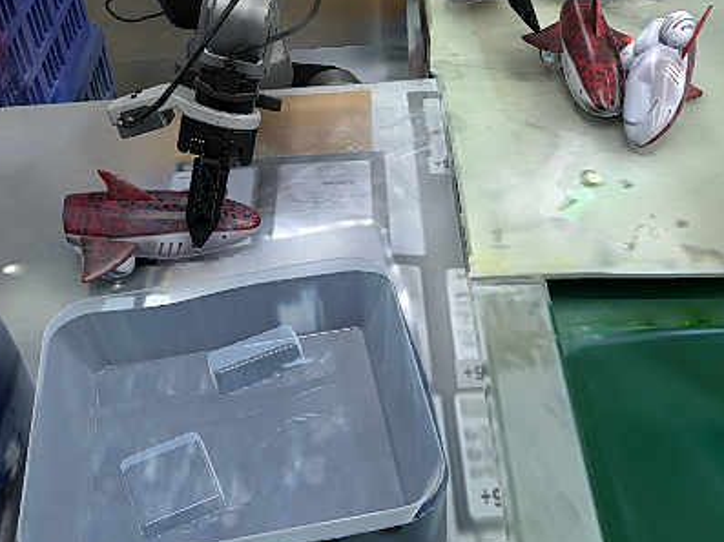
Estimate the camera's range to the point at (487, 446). 22.6 in.
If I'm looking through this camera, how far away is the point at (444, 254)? 28.3 in.
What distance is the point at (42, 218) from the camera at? 31.1 in.
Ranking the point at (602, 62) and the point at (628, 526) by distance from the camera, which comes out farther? The point at (602, 62).
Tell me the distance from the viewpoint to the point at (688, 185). 30.0 in.
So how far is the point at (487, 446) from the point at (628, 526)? 4.2 in.
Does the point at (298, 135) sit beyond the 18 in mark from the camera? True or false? True.
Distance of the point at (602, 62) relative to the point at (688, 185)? 6.0 in.
